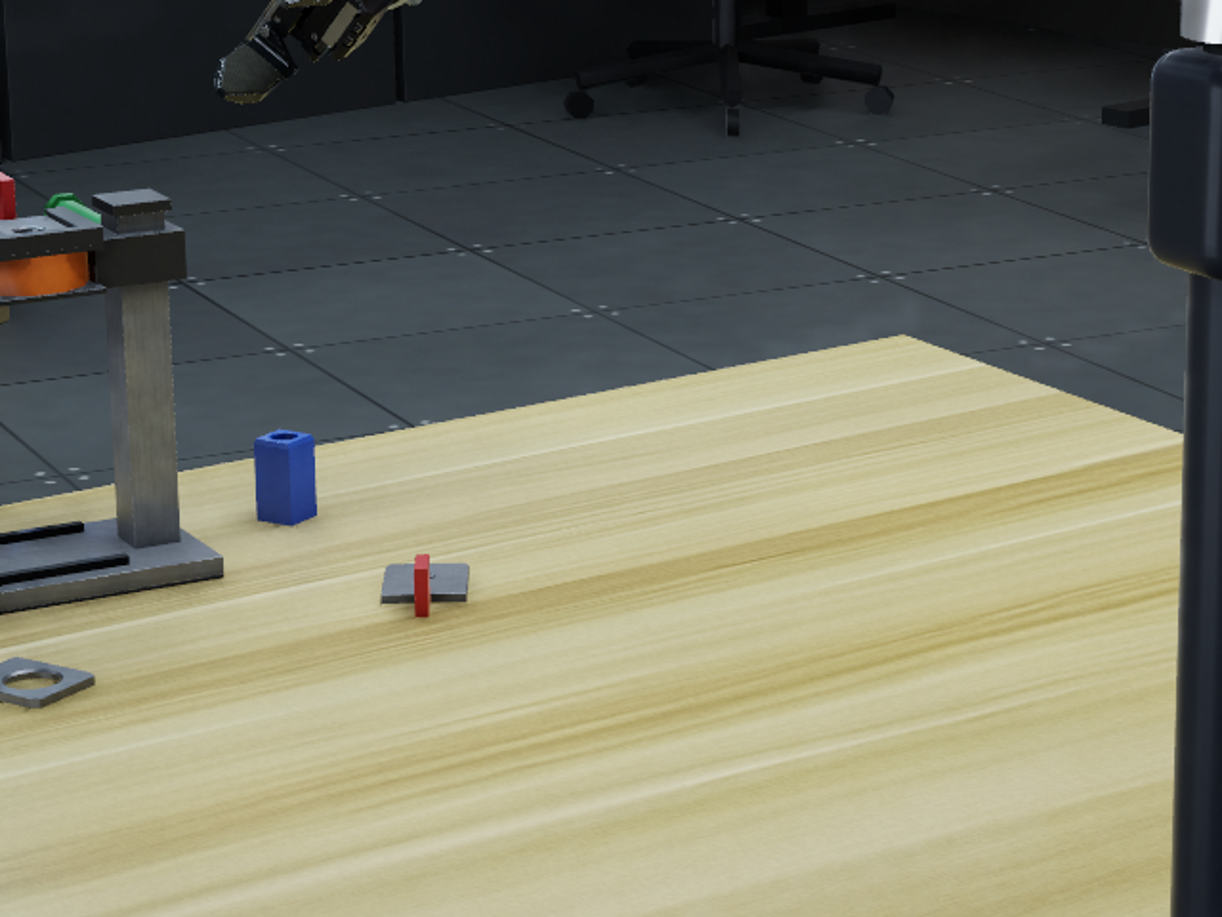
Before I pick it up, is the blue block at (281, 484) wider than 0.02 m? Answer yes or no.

yes

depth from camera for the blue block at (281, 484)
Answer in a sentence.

I'd say 2.02 m.

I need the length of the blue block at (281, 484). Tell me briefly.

0.05 m or so.

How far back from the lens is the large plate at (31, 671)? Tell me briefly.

1.78 m, roughly.

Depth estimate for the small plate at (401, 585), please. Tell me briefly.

Roughly 1.90 m.

